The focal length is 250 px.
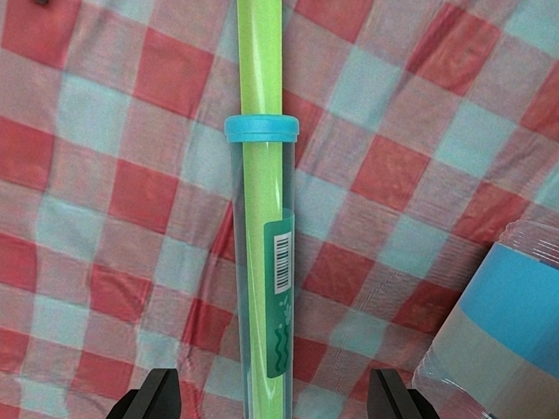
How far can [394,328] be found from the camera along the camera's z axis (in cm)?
15.5

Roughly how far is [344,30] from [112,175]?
134mm

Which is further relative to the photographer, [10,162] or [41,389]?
[41,389]

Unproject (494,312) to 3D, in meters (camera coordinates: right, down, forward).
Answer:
(0.096, 0.046, 0.113)

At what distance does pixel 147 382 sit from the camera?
7.5 centimetres

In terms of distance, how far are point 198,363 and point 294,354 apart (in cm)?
6.1

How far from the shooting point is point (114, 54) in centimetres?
11.7

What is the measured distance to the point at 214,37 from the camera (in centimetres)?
11.6

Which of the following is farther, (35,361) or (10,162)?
(35,361)

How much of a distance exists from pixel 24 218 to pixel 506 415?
0.25m

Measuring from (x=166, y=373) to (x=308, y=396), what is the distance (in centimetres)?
12.9

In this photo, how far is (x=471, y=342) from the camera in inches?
4.63

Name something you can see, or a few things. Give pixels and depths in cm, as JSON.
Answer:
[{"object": "long toy", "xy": [267, 143], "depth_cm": 9.9}]

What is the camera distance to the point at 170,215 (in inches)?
5.37

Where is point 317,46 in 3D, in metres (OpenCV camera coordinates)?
(0.018, -0.076, 0.117)

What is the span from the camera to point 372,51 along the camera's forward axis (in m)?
0.12

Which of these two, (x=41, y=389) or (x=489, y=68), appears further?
(x=41, y=389)

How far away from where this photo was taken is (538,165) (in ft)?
0.43
